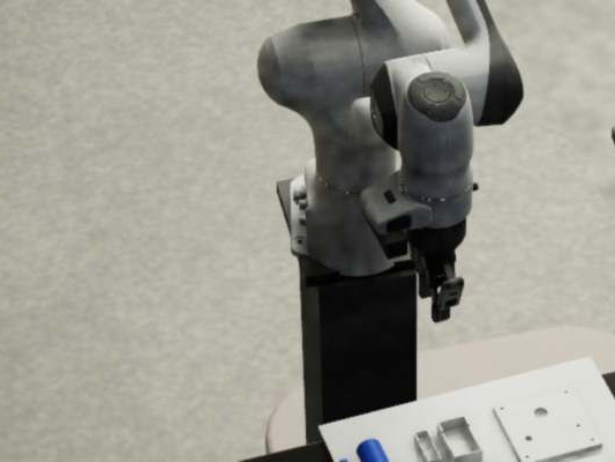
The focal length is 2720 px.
distant one of pixel (299, 317), pixel (419, 36) ... Pixel (299, 317).
pixel (364, 112) distance from lens ... 3.63m.
depth of pixel (518, 433) ... 3.53m.
depth at pixel (130, 260) ... 5.07m.
pixel (403, 411) distance to camera ... 3.57m.
pixel (197, 224) camera range ... 5.14m.
